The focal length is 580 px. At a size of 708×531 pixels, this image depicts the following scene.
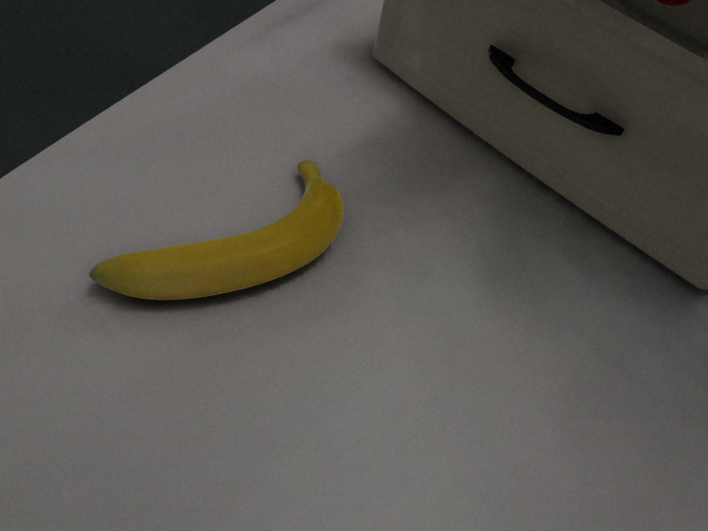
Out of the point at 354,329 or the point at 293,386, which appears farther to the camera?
the point at 354,329

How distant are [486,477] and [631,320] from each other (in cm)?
19.0

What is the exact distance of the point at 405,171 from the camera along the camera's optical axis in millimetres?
526

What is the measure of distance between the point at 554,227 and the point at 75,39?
5.640 ft

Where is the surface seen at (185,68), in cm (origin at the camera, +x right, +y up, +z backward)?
(-16.5, 19.3, -56.4)

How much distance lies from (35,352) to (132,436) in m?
0.088

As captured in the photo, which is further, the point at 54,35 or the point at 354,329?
the point at 54,35

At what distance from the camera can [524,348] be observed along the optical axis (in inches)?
17.00

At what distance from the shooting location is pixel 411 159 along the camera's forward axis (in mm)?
536

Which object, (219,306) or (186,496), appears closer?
(186,496)

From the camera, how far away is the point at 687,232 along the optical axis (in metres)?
0.467

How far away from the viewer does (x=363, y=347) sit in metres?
0.412

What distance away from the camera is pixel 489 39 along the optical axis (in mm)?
501

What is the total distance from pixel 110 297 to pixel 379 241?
8.18 inches

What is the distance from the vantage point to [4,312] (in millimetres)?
386

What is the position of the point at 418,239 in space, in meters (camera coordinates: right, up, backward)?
(0.053, 0.022, -0.479)

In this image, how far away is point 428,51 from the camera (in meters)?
0.555
